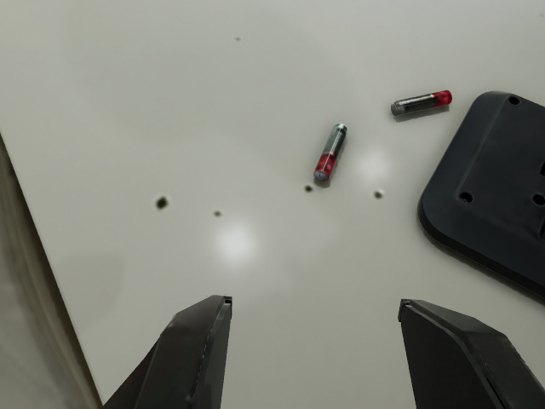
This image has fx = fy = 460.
(1) Is the battery located at (x=322, y=165) nearer the camera than the spot at pixel (x=537, y=34), or is it the reverse?
Solution: The battery located at (x=322, y=165).
(2) i need the depth for the spot at pixel (x=171, y=331)
Solution: 7.3 cm.
(3) Between the spot at pixel (x=178, y=267) and the spot at pixel (x=181, y=51), which is at greater depth?
Solution: The spot at pixel (x=181, y=51).
(4) Which of the spot at pixel (x=173, y=142) and the spot at pixel (x=381, y=385) is at the greater distance from the camera?
Solution: The spot at pixel (x=173, y=142).
(5) Guess how far the spot at pixel (x=352, y=238) is from the lens.
Solution: 26.9 cm.
